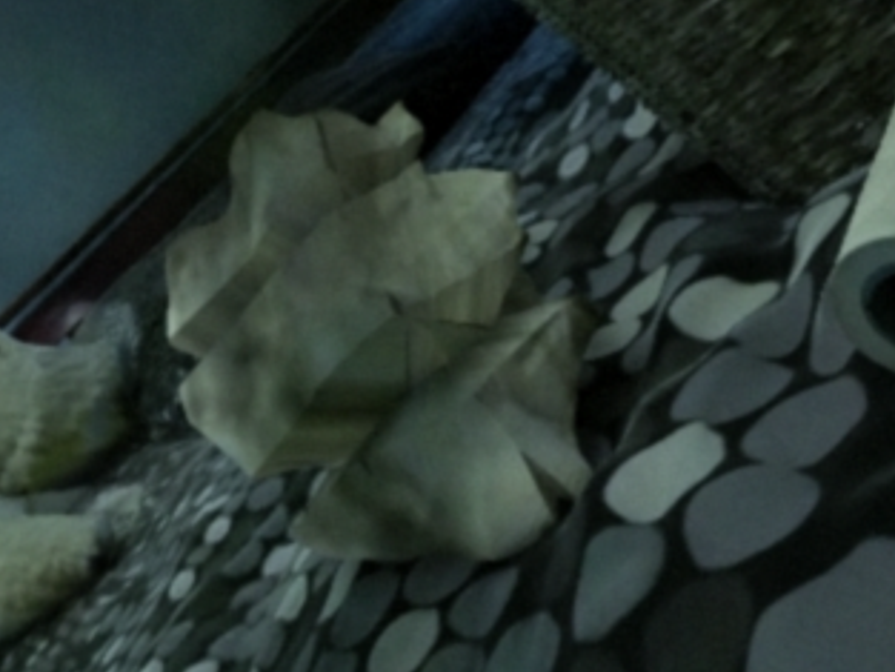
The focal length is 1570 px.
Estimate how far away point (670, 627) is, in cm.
51.6
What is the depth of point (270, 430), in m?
0.719
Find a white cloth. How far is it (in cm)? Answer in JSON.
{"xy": [433, 416], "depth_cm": 67.8}
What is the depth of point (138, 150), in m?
2.220
